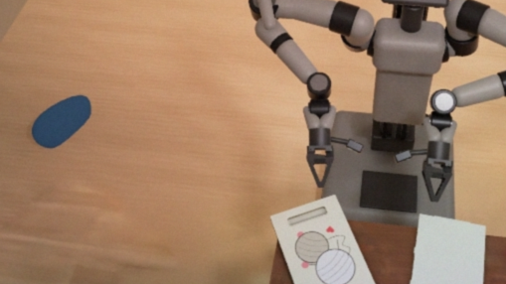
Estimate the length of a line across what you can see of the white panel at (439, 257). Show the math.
Actual size ~ 16.5 cm
Opposite edges: (414, 256), (484, 260)
Size in the image = sqrt((484 - 414)**2 + (260 - 256)**2) = 70 px
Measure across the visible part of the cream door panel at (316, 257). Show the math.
Actual size ~ 17.5 cm
Opposite edges: (288, 268), (356, 243)
Size in the image = sqrt((356 - 288)**2 + (268 - 243)**2) = 72 px
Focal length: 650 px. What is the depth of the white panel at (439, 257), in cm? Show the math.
Distance = focal length * actual size / size in the image = 650 * 16.5 / 70 = 153.2 cm
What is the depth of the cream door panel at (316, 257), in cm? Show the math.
Distance = focal length * actual size / size in the image = 650 * 17.5 / 72 = 158.0 cm
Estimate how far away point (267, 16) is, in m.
1.715
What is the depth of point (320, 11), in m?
1.736
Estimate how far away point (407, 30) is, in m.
1.796
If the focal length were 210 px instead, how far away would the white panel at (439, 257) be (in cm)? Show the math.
Distance = focal length * actual size / size in the image = 210 * 16.5 / 70 = 49.5 cm
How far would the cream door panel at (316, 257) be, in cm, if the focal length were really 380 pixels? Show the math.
Distance = focal length * actual size / size in the image = 380 * 17.5 / 72 = 92.4 cm
